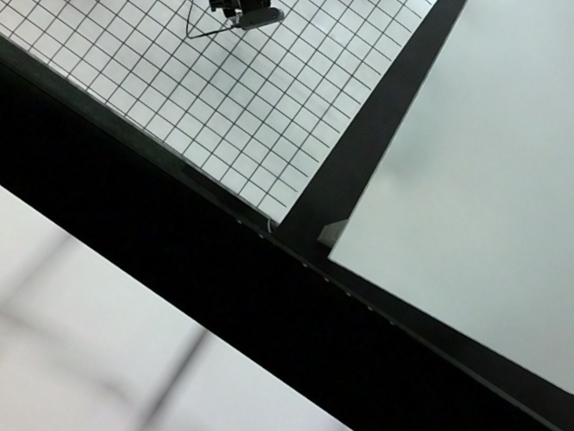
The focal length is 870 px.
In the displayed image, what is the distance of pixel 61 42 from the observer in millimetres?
1790

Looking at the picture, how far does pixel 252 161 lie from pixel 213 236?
76.5cm

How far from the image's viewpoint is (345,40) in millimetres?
1841

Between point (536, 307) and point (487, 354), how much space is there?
779mm

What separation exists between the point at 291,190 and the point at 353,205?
31.04 inches

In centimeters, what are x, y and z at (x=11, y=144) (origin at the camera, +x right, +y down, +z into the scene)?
(-78.6, -20.4, 250.6)

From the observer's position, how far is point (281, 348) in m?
2.545

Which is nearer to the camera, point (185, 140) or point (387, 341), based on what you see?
point (185, 140)

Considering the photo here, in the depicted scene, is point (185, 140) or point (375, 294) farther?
point (375, 294)

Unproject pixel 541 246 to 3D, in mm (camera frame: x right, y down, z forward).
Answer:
(547, 68, 1856)

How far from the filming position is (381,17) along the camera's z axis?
185.1 centimetres

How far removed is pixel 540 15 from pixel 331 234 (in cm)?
77.5

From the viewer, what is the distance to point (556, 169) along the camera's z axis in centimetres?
186.7

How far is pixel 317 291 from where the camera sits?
2.563 metres

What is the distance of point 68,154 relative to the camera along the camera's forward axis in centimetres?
251.9

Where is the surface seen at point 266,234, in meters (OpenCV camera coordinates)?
(-0.058, 0.052, 2.478)

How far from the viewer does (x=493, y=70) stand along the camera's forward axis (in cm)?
186.6

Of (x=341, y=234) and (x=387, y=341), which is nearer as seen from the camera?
(x=341, y=234)

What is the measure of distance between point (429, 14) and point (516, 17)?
77.9cm

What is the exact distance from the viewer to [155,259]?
2.526 m

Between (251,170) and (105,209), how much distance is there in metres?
0.840
